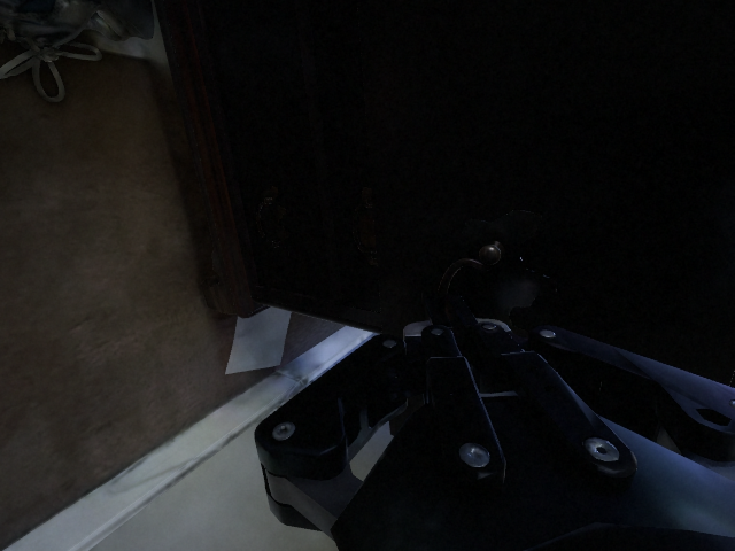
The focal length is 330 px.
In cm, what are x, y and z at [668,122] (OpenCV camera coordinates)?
(9.8, -5.0, 10.8)

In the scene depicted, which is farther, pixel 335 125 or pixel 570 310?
pixel 335 125

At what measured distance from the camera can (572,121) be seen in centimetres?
12.2

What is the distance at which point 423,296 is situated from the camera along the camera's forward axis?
0.160 meters

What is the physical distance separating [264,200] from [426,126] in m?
0.356

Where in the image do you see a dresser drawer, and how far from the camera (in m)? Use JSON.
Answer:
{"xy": [278, 118], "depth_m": 0.416}

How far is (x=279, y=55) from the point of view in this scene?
0.385 m

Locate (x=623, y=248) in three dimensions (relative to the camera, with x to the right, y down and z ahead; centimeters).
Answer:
(9.6, -1.0, 12.6)

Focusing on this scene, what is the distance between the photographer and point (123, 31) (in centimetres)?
43.3

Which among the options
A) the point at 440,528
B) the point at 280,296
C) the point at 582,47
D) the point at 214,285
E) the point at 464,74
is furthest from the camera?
the point at 214,285

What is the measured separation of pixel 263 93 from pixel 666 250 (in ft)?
1.436

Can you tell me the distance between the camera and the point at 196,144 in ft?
1.591

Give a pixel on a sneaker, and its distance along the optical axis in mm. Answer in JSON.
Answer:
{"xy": [45, 18], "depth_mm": 359}

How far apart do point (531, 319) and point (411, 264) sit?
0.208ft

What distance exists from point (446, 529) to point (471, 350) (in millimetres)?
74

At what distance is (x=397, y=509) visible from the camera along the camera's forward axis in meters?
0.065

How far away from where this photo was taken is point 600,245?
0.130 m

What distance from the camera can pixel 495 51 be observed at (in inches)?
5.04

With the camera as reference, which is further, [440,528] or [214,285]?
[214,285]
